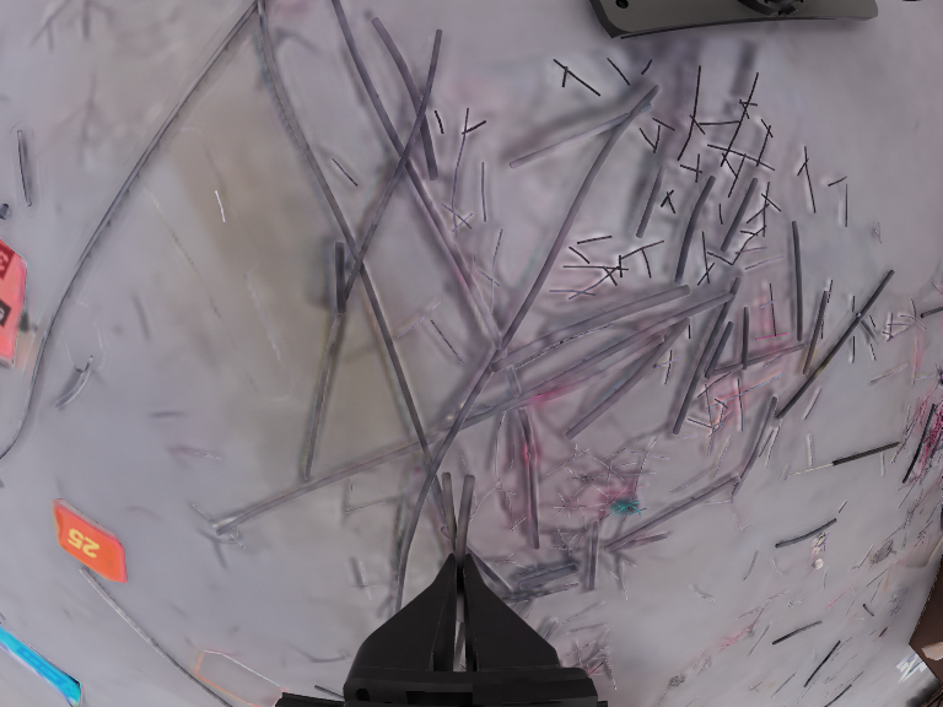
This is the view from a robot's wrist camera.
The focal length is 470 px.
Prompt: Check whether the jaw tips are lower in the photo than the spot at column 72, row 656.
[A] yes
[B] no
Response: [B] no

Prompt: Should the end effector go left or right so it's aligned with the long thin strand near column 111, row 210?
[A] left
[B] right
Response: [A] left

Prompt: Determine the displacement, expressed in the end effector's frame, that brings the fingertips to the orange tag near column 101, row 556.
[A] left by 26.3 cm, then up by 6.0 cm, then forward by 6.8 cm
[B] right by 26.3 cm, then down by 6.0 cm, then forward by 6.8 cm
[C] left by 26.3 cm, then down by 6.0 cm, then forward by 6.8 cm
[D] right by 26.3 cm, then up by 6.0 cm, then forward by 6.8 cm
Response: [C] left by 26.3 cm, then down by 6.0 cm, then forward by 6.8 cm

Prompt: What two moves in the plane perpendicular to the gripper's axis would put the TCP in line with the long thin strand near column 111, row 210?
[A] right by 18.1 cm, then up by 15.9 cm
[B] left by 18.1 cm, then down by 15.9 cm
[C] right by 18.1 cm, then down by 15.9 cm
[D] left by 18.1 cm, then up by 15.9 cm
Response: [D] left by 18.1 cm, then up by 15.9 cm

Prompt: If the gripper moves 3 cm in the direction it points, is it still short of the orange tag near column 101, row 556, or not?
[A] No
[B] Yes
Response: [B] Yes

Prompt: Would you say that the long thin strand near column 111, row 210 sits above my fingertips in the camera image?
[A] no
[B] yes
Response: [B] yes

